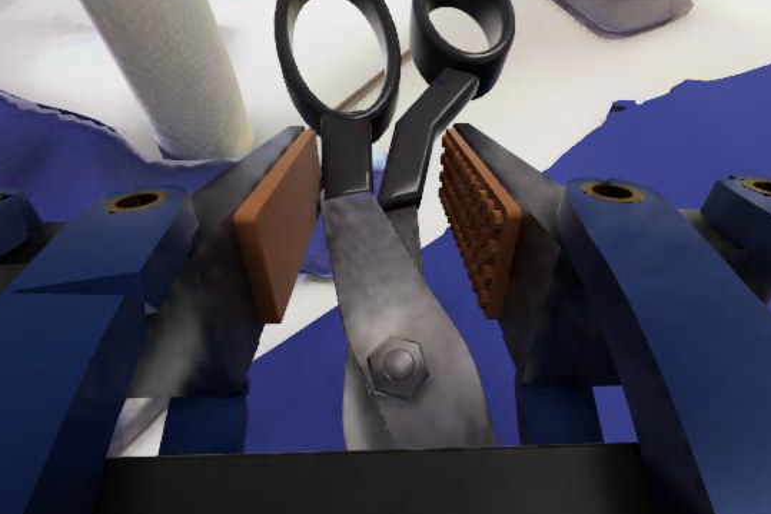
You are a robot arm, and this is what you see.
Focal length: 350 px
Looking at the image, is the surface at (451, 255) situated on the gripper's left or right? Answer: right
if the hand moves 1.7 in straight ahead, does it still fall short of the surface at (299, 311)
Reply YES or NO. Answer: YES
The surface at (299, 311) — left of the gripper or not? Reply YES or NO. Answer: YES
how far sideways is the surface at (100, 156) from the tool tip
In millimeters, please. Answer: left: 189 mm
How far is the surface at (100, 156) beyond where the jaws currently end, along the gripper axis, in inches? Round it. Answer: 6 in
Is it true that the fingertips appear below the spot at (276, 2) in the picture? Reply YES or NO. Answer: YES
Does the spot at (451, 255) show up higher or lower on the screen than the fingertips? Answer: lower
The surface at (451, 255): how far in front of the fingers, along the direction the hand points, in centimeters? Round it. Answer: 9 cm
